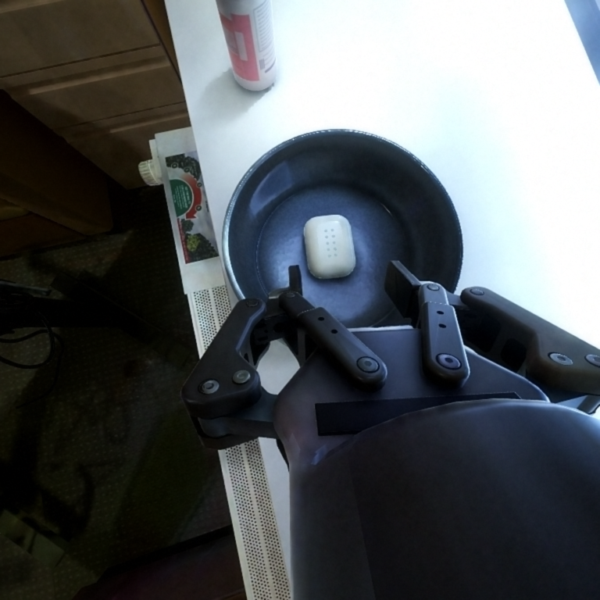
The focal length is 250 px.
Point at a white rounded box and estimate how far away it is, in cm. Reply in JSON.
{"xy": [333, 237], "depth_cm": 22.7}
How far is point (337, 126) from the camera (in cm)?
27.1
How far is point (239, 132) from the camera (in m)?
0.269
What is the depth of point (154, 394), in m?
0.984
